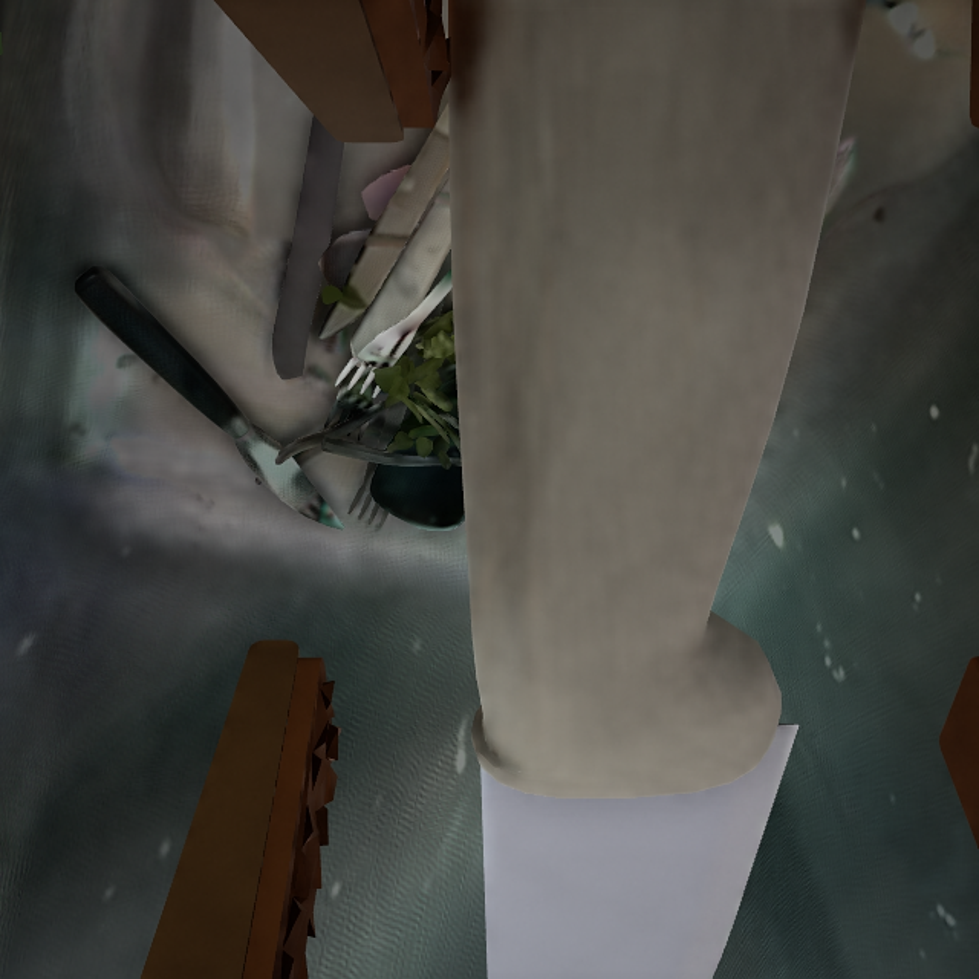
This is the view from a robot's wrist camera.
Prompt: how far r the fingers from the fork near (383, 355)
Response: about 42.0 centimeters

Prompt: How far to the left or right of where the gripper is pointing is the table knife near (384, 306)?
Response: left: 6.0 centimeters

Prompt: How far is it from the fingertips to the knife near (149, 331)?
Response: about 43.3 centimeters

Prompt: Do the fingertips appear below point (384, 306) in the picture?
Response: yes

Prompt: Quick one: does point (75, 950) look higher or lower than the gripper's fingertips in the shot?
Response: lower

